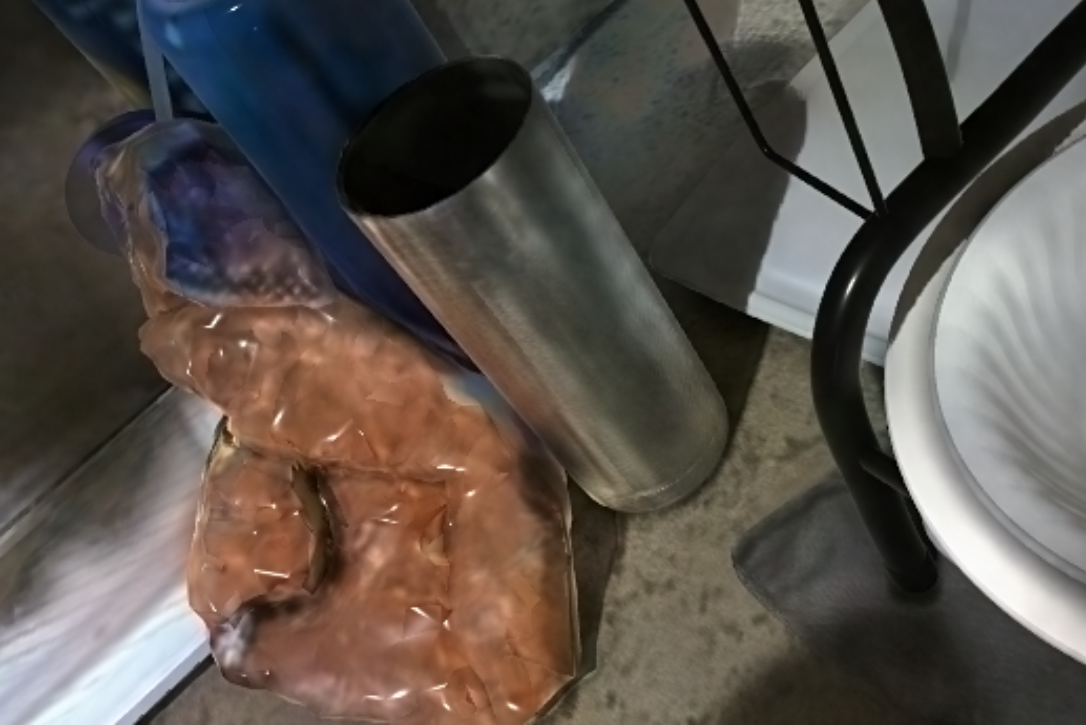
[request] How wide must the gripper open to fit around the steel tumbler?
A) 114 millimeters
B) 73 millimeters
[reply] B
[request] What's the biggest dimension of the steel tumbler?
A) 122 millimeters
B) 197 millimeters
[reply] B
